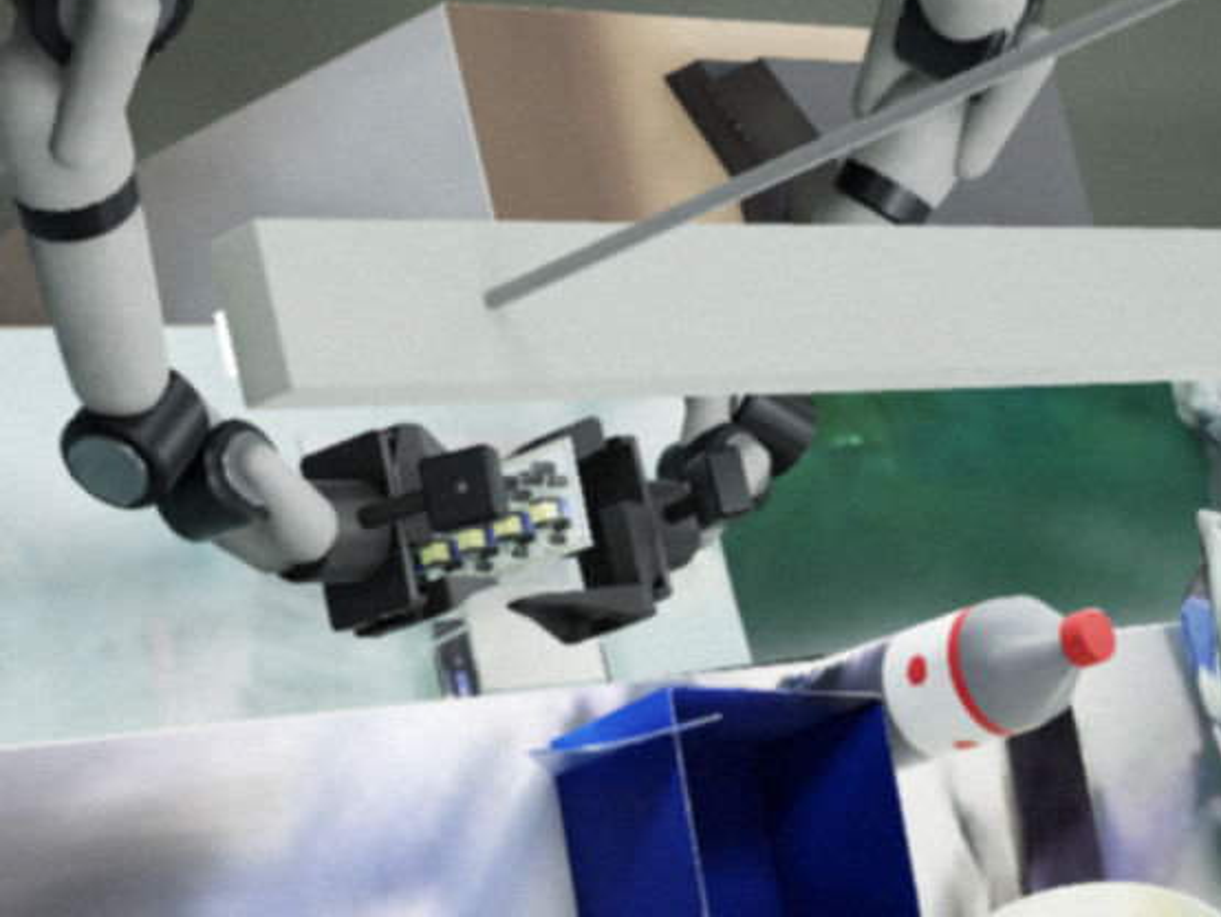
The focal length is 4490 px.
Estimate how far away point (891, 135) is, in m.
2.808
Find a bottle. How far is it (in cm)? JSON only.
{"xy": [1019, 653], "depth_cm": 226.1}
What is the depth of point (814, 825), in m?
2.320
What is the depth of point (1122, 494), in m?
3.386
